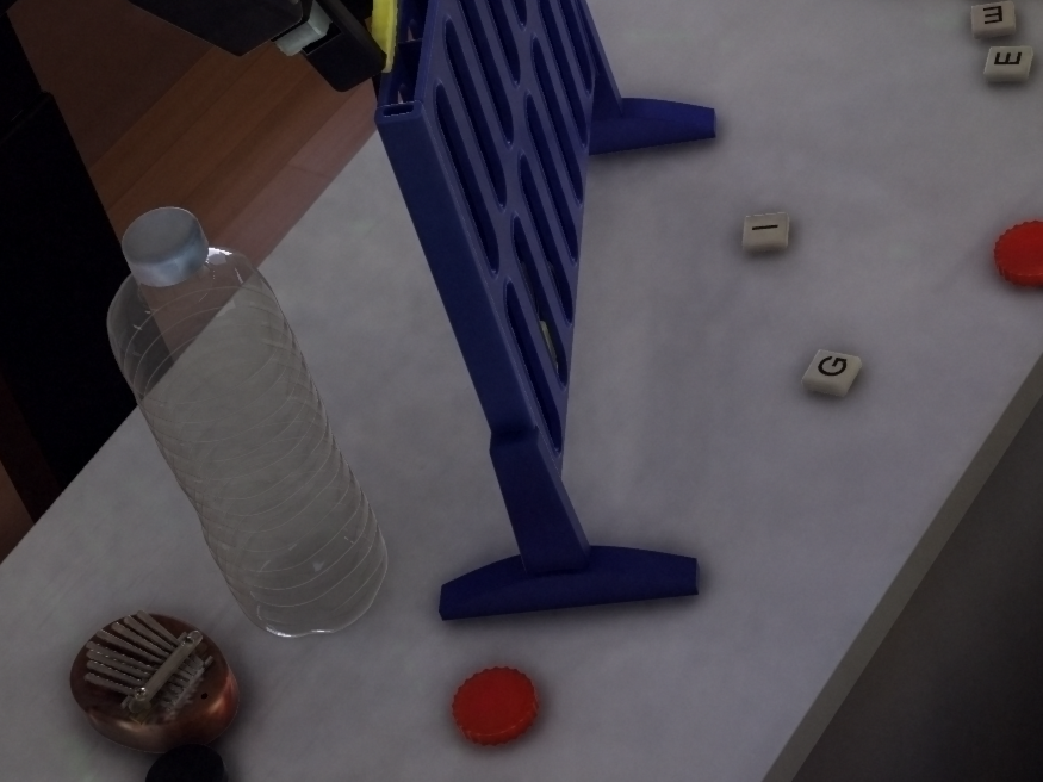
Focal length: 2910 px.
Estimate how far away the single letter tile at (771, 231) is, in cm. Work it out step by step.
True size ≈ 2.0 cm
Edges: (742, 234), (788, 230)
Size in the image = √((788 - 742)² + (234 - 230)²) = 46 px
Depth = focal length · true size / size in the image = 2910 · 2.0 / 46 = 126.5 cm
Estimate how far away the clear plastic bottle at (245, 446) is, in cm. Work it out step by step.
True size ≈ 6.2 cm
Edges: (176, 480), (325, 408)
Size in the image = √((325 - 176)² + (480 - 408)²) = 165 px
Depth = focal length · true size / size in the image = 2910 · 6.2 / 165 = 109.3 cm
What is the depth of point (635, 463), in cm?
116.7
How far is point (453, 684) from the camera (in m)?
1.11
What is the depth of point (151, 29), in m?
2.56
